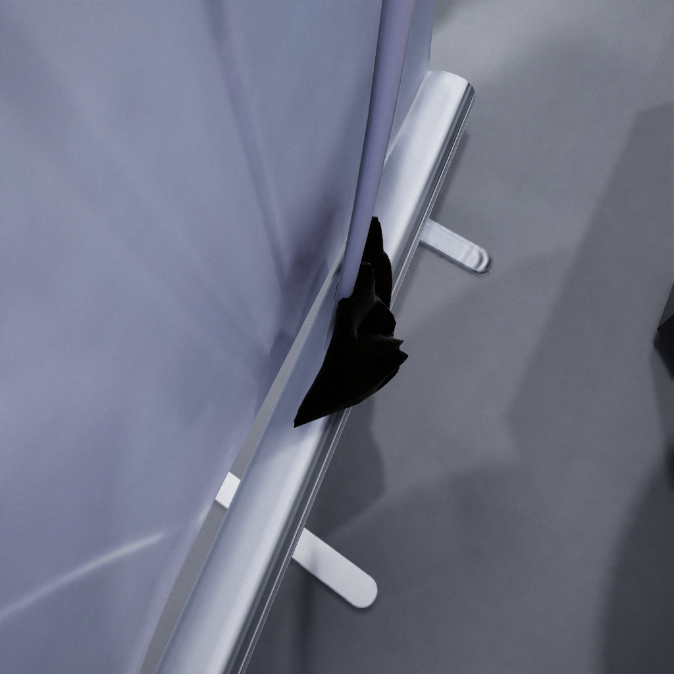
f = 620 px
How far is the surface at (622,177) to the black cloth at (376,360) (m)? Format: JSON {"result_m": 0.517}
How far is the surface at (603,245) from me, looking through this camera (m)? Format: JSON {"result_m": 0.857}
How much distance lies between the surface at (635,520) and the surface at (321,414), point to point (m)? Format: JSON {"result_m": 0.399}
Need depth of the black cloth at (376,360) from the camera. I need it in m. Format: JSON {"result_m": 0.648}
